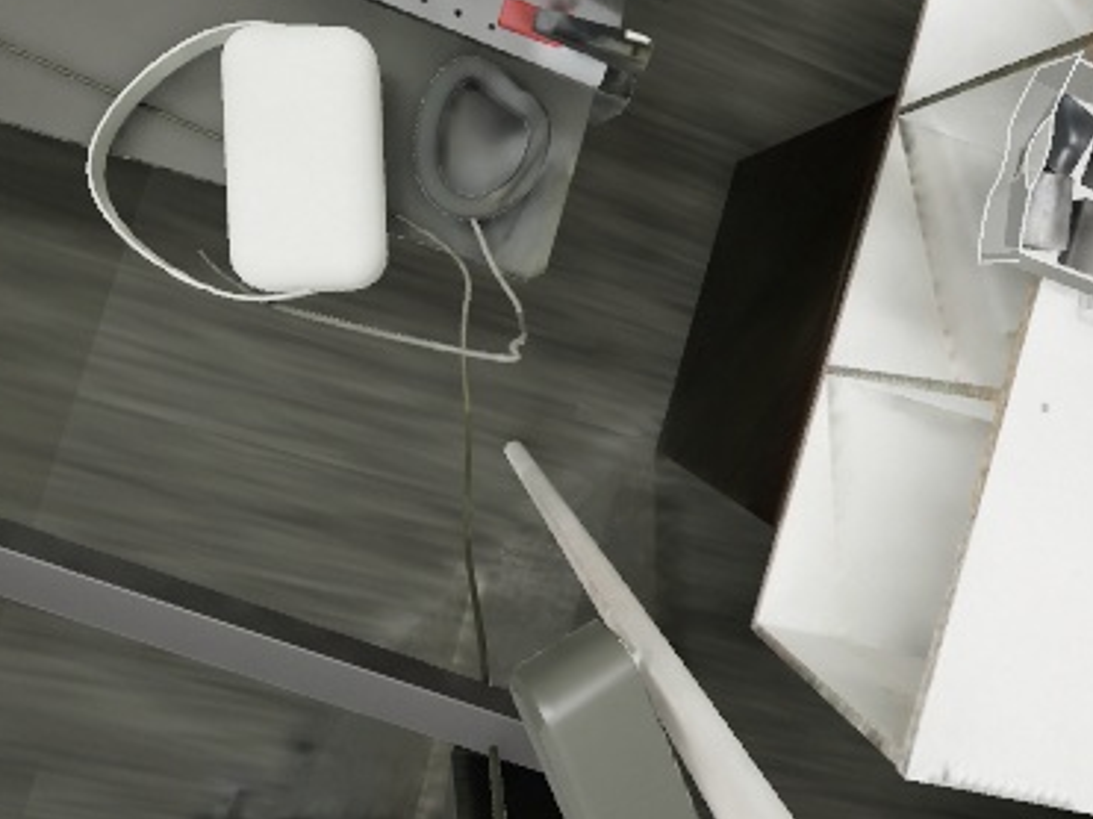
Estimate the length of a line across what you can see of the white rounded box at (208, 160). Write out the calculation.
Actual span ≈ 20.2 cm
Opposite edges: (89, 160), (382, 160)
Span in pixels = 382 - 89 = 293 px
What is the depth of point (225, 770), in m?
1.369
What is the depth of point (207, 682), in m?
1.358
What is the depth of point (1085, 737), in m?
0.700
